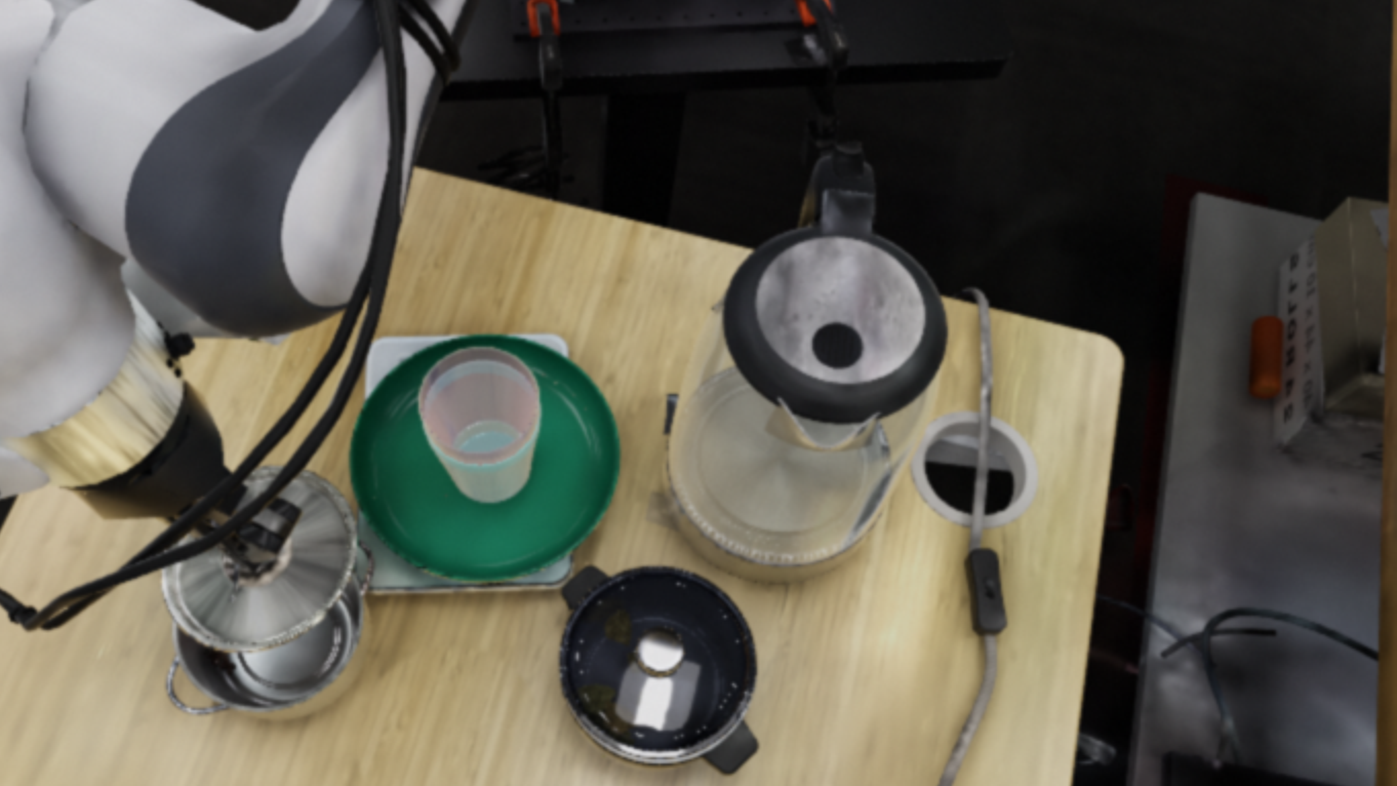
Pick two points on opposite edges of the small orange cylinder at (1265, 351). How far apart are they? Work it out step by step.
Physical span ≈ 13.1 cm
Endpoints: (1263, 400), (1268, 316)
Apparent span = √((1268 - 1263)² + (400 - 316)²) = 84 px
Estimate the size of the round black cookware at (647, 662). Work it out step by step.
Physical span ≈ 12.3 cm
Endpoints: (560, 662), (756, 662)
Apparent span = 756 - 560 = 196 px
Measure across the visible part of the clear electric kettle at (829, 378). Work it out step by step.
Physical span ≈ 13.7 cm
Endpoints: (707, 317), (926, 427)
Apparent span = √((926 - 707)² + (427 - 317)²) = 245 px
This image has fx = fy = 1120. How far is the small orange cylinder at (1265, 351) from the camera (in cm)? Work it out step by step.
Depth = focal length × physical span / apparent span = 1120 × 13.1 / 84 = 174.7 cm
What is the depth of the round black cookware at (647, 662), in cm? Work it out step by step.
Depth = focal length × physical span / apparent span = 1120 × 12.3 / 196 = 70.3 cm
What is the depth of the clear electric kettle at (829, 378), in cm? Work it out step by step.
Depth = focal length × physical span / apparent span = 1120 × 13.7 / 245 = 62.6 cm
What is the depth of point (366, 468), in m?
0.776
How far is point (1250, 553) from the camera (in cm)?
159.5
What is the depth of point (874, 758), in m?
0.748
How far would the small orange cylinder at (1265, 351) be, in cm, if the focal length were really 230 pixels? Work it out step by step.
Depth = focal length × physical span / apparent span = 230 × 13.1 / 84 = 35.9 cm
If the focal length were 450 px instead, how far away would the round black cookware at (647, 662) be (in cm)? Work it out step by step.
Depth = focal length × physical span / apparent span = 450 × 12.3 / 196 = 28.2 cm
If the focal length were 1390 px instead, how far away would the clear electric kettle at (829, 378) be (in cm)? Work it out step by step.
Depth = focal length × physical span / apparent span = 1390 × 13.7 / 245 = 77.7 cm
